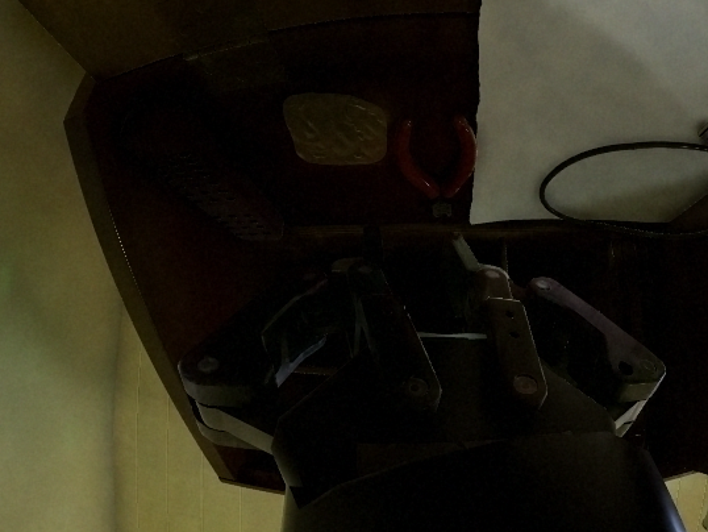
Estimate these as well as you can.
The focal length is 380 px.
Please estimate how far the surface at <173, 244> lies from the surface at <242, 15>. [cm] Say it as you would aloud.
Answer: Sixteen centimetres.
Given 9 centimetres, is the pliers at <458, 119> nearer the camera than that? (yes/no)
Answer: No.
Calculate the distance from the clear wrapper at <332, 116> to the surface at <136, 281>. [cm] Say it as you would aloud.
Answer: Fifteen centimetres.
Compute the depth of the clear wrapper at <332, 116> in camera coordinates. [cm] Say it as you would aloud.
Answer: Eighteen centimetres.
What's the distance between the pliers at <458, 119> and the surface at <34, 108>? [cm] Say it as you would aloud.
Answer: Sixty-nine centimetres.
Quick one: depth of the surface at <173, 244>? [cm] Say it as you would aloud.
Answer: Twenty-three centimetres.
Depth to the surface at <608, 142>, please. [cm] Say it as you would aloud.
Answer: Eighteen centimetres.
